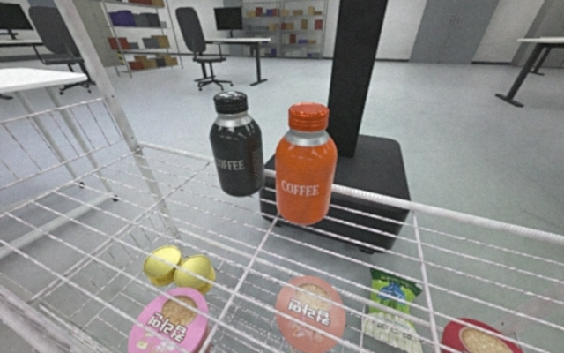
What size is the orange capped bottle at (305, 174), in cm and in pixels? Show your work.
Actual span ≈ 13.0 cm
Endpoints: (305, 102), (305, 225)
Span in the image = 225 - 102 = 123 px
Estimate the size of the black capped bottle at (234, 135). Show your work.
Actual span ≈ 13.1 cm
Endpoints: (229, 90), (243, 197)
Span in the image = sqrt((243 - 229)^2 + (197 - 90)^2) = 108 px
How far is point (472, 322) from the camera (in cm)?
29.4
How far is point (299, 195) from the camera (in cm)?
21.0
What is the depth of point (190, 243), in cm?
92.9
